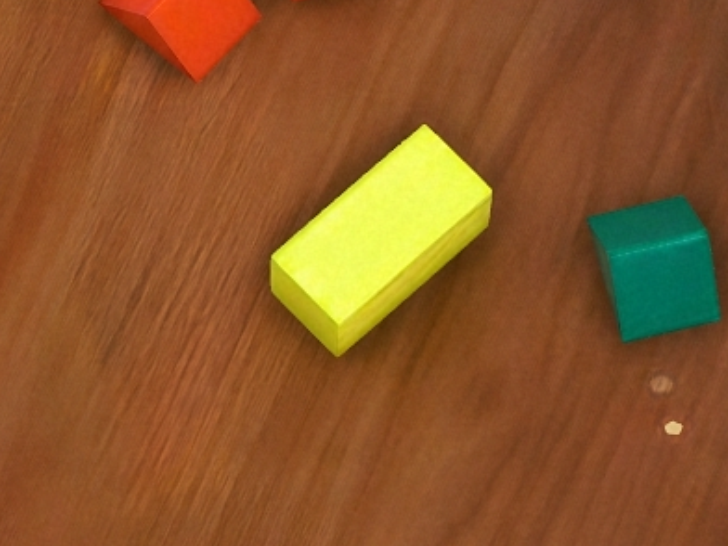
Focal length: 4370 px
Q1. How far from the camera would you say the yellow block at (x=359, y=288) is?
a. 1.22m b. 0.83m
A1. a. 1.22m

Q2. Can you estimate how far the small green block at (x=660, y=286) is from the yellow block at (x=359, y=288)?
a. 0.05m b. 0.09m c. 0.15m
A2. b. 0.09m

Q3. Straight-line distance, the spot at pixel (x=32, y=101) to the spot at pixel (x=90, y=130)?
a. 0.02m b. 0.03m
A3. a. 0.02m

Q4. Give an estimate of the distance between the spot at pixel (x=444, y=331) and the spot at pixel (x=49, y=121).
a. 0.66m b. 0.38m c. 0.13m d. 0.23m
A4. c. 0.13m

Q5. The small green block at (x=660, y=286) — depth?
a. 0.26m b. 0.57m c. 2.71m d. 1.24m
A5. d. 1.24m

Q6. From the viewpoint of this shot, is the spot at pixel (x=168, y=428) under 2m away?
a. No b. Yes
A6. b. Yes

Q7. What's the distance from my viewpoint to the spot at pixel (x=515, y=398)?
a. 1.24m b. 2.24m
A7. a. 1.24m

